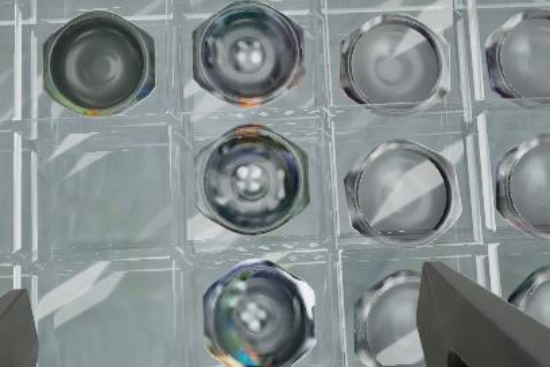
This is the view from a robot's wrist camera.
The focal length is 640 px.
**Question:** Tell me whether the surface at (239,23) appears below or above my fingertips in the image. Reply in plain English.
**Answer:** The surface at (239,23) appears above the fingertips in the image.

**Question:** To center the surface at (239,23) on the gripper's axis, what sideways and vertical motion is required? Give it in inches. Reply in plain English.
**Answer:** The sideways and vertical offset from the gripper's axis to the surface at (239,23) is 0.5 in to the right and 0.8 in down.

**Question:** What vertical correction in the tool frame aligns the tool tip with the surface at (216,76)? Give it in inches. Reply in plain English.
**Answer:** The up/down offset of the surface at (216,76) from the tool axis, in gripper coordinates, is 1.6 in down.

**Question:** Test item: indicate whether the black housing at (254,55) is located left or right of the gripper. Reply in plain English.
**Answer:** Right, as far as I can tell.

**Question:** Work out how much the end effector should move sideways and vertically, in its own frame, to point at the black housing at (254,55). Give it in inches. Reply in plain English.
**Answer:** The alignment correction needed for the black housing at (254,55) in the end effector's frame is 0.7 in to the right and 1.3 in down.

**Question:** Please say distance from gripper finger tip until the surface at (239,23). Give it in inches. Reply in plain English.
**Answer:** It's 8.3 in.

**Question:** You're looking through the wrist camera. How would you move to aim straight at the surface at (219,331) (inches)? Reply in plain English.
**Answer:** That's 0.0 in to the left and 5.4 in down.

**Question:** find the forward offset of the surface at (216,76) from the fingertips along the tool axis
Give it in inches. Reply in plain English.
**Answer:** 7.7 in more.

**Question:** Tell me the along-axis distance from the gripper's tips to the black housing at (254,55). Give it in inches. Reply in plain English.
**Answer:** Close to 7.9 in.

